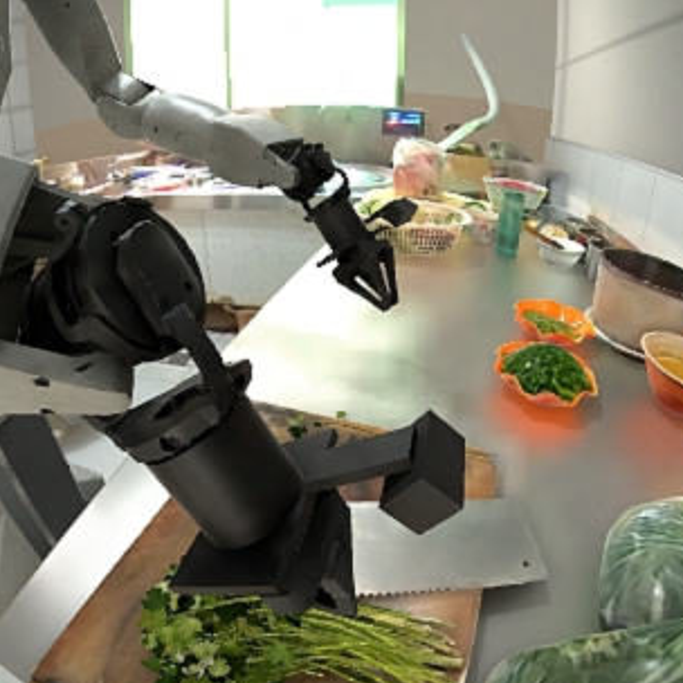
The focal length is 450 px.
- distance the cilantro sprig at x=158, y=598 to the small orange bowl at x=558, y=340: 70.4 centimetres
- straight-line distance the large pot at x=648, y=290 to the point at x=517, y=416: 34.2 centimetres
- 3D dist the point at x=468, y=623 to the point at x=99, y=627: 29.6 centimetres
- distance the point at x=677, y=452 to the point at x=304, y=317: 64.9 centimetres
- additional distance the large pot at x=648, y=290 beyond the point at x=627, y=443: 11.6 centimetres
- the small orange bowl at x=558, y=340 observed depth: 71.0 centimetres
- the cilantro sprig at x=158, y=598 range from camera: 22.7 centimetres
